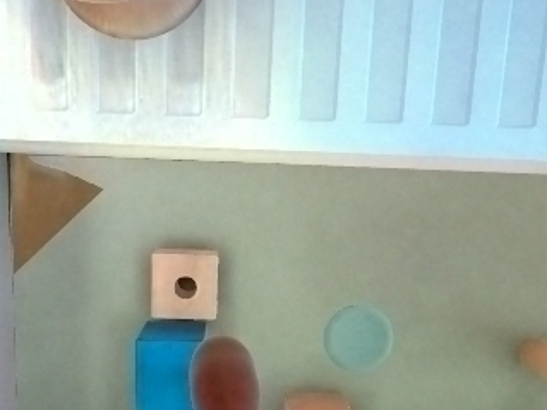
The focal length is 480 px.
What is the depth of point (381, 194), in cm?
22.3
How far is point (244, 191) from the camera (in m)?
0.22
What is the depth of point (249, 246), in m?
0.23
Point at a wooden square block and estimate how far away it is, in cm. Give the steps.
Position in the image: (168, 306)
Opposite edges: (184, 249), (184, 318)
Size in pixels = 318 - 249 = 69 px
Real size: about 3.1 cm
Depth = focal length * real size / size in pixels = 480 * 3.1 / 69 = 21.6 cm
